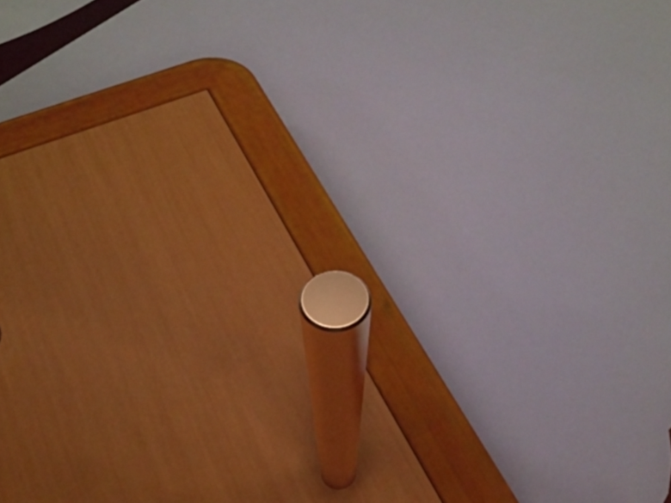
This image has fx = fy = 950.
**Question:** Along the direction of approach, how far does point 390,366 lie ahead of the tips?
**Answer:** 5.4 centimetres

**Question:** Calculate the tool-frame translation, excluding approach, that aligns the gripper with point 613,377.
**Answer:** right by 4.7 centimetres; down by 2.7 centimetres

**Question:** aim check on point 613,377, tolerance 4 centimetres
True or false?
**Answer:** false

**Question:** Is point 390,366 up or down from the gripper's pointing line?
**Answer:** down

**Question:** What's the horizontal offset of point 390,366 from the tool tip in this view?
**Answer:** right by 0.9 centimetres

